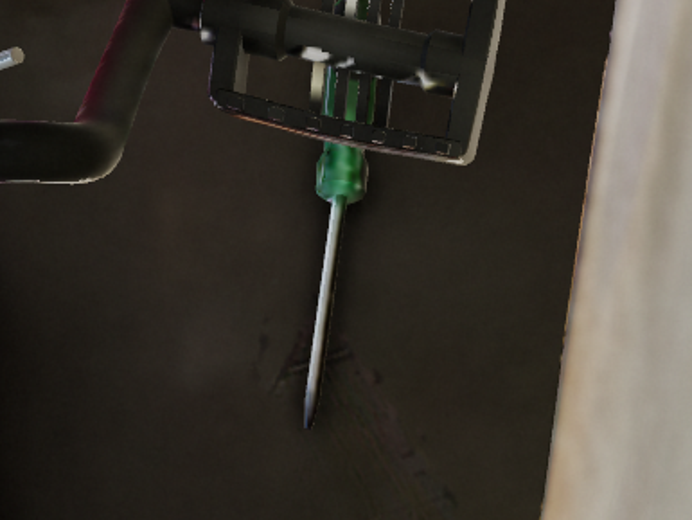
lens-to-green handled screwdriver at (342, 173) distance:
41.5in
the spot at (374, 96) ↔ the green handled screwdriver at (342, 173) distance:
1.8in
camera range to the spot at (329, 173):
41.5in
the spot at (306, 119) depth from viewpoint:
31.1in
